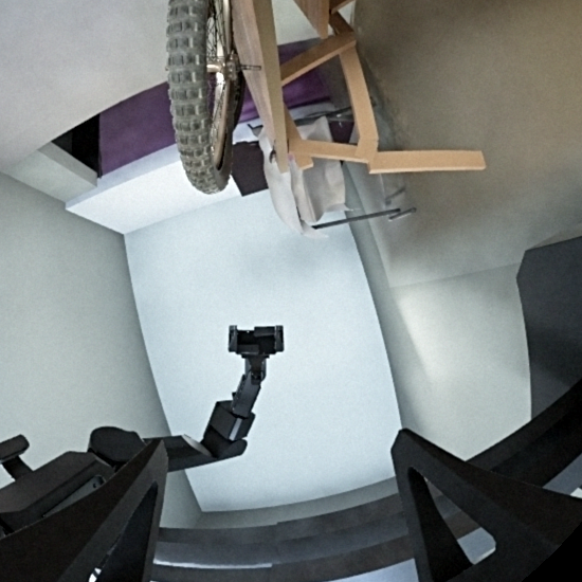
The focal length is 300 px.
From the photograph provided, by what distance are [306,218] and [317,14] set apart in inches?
39.86

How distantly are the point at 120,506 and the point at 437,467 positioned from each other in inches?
3.38

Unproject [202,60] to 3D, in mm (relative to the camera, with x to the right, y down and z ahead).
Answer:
(-91, -251, 244)

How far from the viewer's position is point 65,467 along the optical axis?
36.0 centimetres

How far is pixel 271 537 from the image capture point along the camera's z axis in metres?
0.339

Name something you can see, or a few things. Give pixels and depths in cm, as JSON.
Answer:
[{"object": "silver wheel", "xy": [225, 68], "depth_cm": 40.7}]

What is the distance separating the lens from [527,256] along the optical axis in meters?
0.538

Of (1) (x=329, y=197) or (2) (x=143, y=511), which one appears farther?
(1) (x=329, y=197)

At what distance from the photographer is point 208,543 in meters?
0.332

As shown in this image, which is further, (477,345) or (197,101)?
(477,345)

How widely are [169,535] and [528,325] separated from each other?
86.8 centimetres

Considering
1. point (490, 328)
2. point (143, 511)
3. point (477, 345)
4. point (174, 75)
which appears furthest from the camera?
point (477, 345)

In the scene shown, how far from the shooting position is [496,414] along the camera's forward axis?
1.133 meters

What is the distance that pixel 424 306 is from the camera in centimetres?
179.3

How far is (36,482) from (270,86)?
0.834 metres

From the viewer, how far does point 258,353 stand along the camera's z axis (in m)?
0.707

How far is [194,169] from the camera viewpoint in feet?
1.202

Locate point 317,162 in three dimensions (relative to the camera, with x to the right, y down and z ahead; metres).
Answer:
(0.159, -0.686, 1.490)
